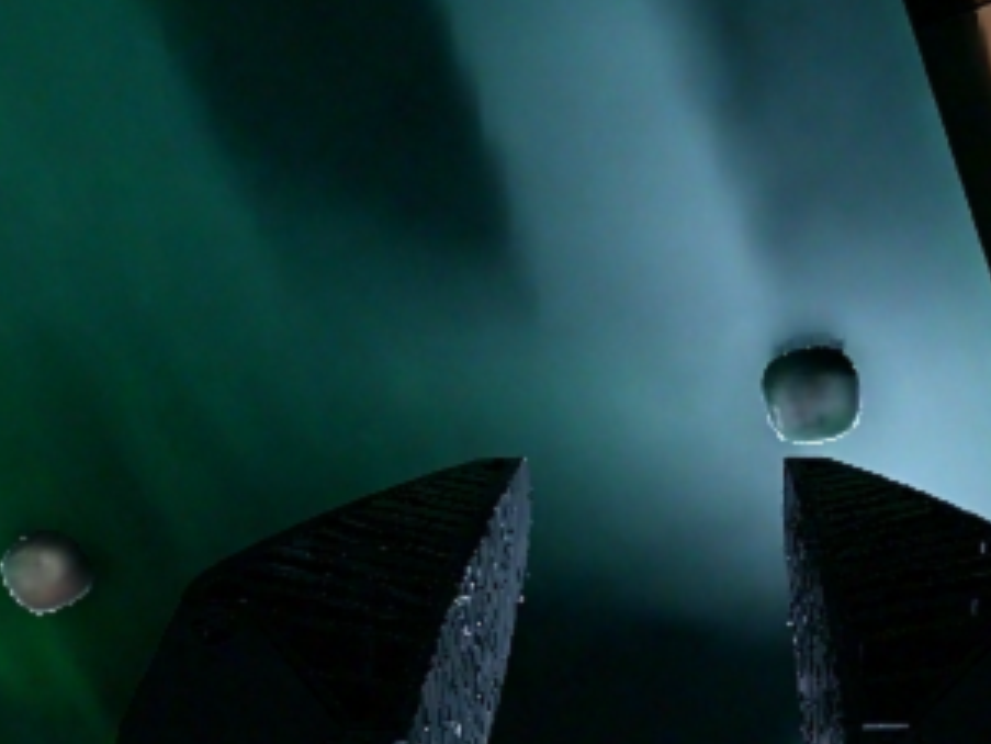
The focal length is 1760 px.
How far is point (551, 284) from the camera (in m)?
0.25
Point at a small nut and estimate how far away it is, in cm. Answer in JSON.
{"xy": [47, 577], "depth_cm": 25.6}
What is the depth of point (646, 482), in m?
0.26
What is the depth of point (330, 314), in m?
0.25
